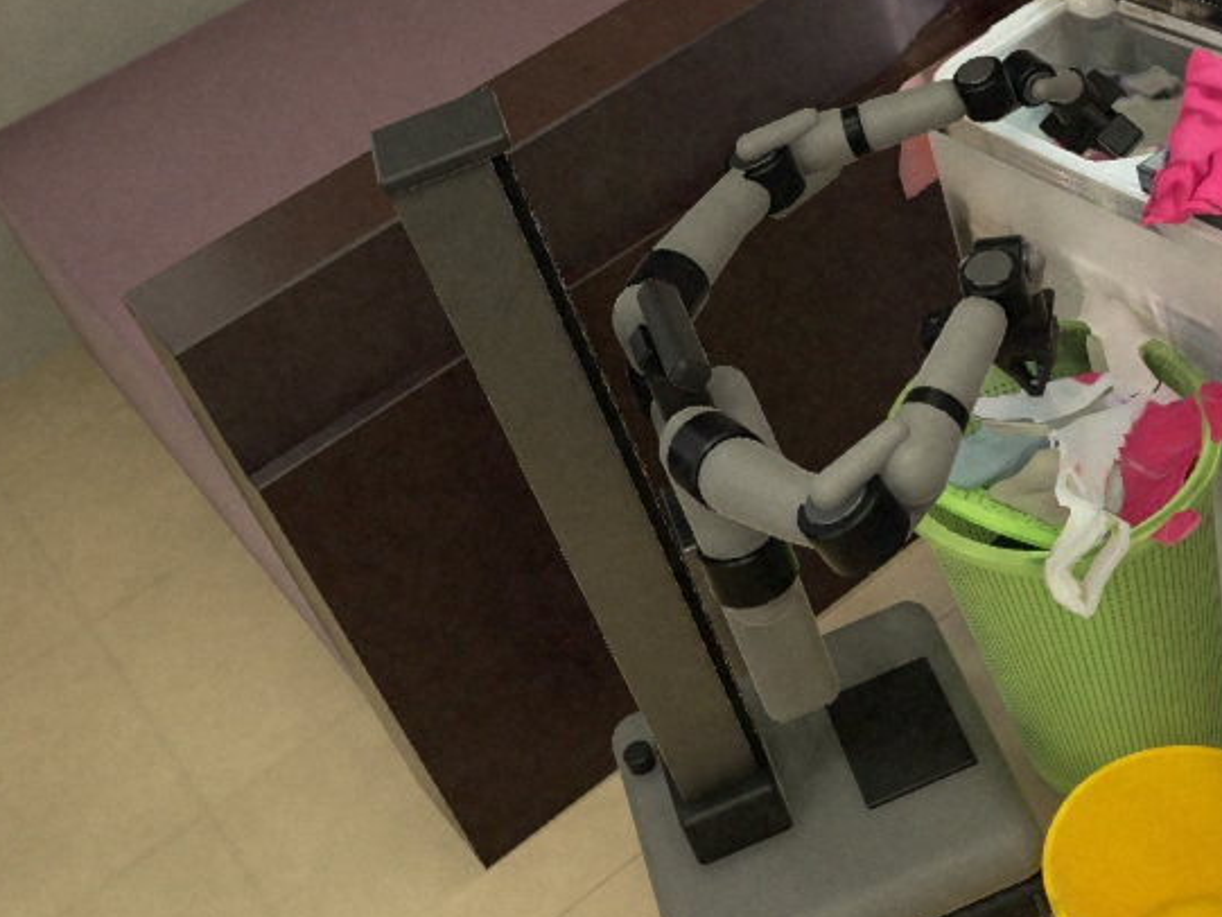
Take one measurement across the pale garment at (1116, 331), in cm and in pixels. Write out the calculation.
Actual span ≈ 13.5 cm
Edge pixels: (1106, 293), (1134, 395)
Span in the image = √((1134 − 1106)² + (395 − 293)²) = 106 px
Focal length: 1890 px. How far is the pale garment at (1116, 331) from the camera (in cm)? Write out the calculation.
Distance from the camera = focal length × actual span / span in the image = 1890 × 13.5 / 106 = 240.7 cm
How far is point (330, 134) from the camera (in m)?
3.414
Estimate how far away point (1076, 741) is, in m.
2.383
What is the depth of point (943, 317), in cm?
199.0
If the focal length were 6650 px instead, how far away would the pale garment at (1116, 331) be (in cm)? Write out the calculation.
Distance from the camera = focal length × actual span / span in the image = 6650 × 13.5 / 106 = 846.9 cm
